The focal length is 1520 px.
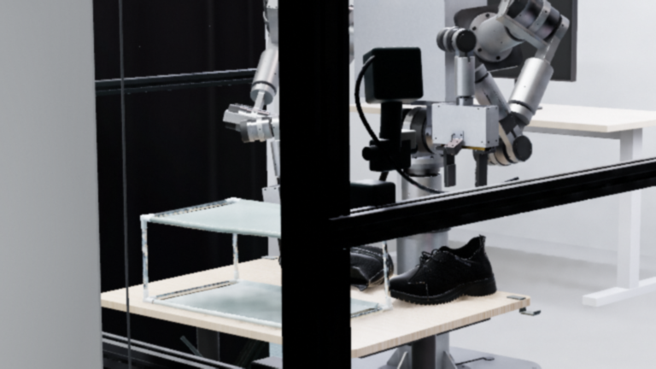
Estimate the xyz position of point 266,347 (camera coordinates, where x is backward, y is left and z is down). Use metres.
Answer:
(-5.104, 0.207, 0.545)

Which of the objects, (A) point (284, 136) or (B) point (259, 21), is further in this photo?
(B) point (259, 21)

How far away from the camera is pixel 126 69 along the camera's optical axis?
14.931 ft

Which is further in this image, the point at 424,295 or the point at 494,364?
the point at 494,364

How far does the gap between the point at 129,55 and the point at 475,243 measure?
159.5 cm

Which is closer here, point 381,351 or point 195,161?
point 381,351

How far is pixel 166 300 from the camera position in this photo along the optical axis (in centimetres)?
332.8

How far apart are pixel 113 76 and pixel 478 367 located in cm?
141.5

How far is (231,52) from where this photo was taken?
15.980 feet

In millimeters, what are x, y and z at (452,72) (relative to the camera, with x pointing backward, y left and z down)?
(-3616, -295, -267)

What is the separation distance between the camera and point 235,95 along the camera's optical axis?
4.89 metres

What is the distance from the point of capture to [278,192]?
3451 millimetres

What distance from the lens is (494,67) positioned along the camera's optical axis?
356.9 centimetres

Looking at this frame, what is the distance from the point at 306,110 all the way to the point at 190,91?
2.93 metres

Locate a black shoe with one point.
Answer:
(474, 266)

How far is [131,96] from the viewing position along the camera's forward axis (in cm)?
459.0

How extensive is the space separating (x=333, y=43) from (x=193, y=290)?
1.67 m

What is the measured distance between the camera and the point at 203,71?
476.0cm
